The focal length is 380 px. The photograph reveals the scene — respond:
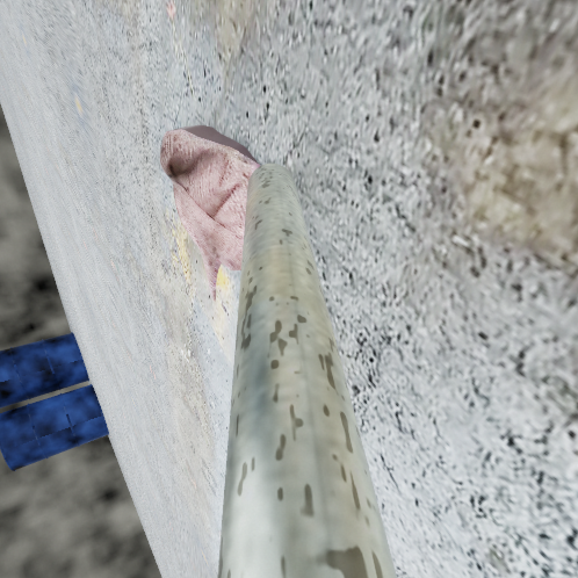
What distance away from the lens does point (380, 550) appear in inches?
2.37

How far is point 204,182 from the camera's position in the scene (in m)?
0.367

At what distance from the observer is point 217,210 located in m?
0.371

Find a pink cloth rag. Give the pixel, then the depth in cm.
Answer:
[219,172], 35.3 cm

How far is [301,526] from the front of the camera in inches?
2.31

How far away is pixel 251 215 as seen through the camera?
20.6 centimetres

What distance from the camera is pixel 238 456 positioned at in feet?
0.253

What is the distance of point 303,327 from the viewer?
110mm

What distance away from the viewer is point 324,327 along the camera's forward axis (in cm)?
11.7
